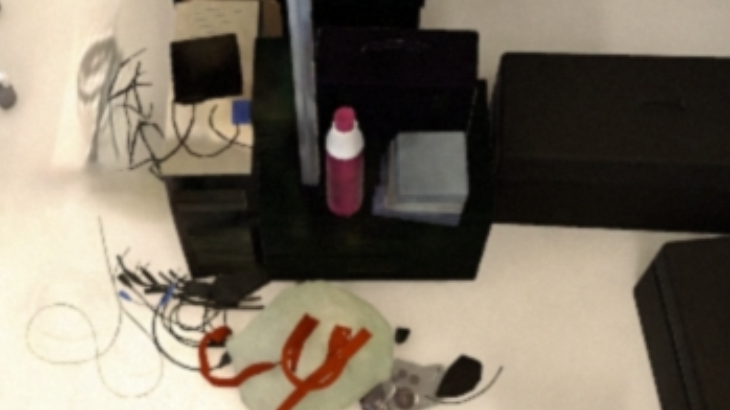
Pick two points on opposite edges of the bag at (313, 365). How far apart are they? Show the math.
True size: about 40.4 cm
Edge pixels: (245, 405), (388, 322)
Size in the image = sqrt((388 - 245)^2 + (405 - 322)^2) = 165 px
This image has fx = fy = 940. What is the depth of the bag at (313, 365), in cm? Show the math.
Distance = focal length * true size / size in the image = 940 * 40.4 / 165 = 230.2 cm
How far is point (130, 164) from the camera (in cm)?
259.2
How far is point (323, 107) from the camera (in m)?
2.03
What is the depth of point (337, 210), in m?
2.04
